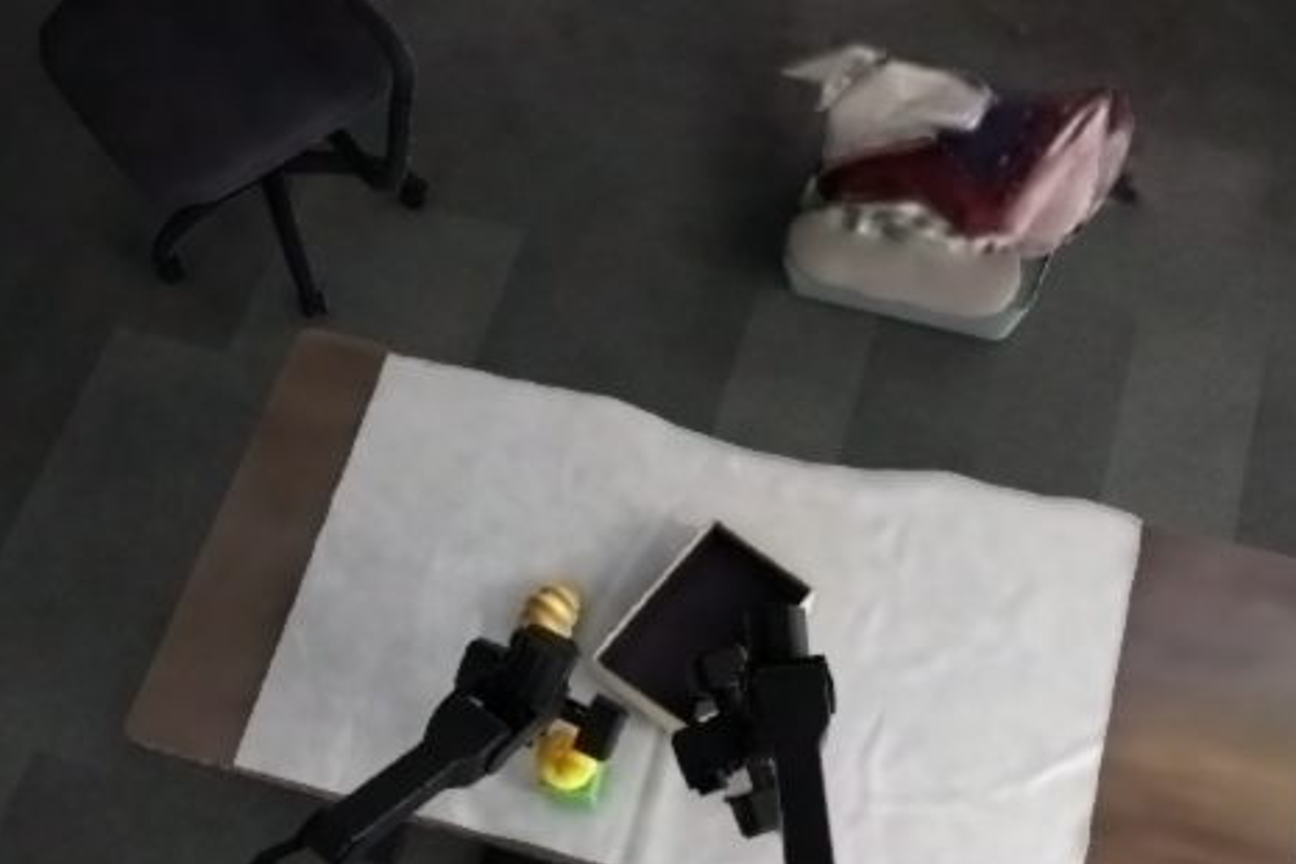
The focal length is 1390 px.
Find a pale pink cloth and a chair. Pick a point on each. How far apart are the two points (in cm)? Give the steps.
Pale pink cloth: pixel (1096, 154), depth ≈ 266.4 cm
Chair: pixel (224, 104), depth ≈ 244.2 cm
Difference in the image plane ≈ 160.4 cm
Depth difference = 266.4 - 244.2 = 22.2 cm
Total distance = √(difference in the image plane² + depth difference²) = √(160.4² + 22.2²) = 161.9 cm
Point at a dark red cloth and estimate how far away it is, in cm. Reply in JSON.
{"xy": [870, 182], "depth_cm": 264.6}
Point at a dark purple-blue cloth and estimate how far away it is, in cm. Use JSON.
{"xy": [1004, 132], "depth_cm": 270.4}
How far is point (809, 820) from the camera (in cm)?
114.7
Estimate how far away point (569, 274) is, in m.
2.857
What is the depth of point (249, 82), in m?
2.458
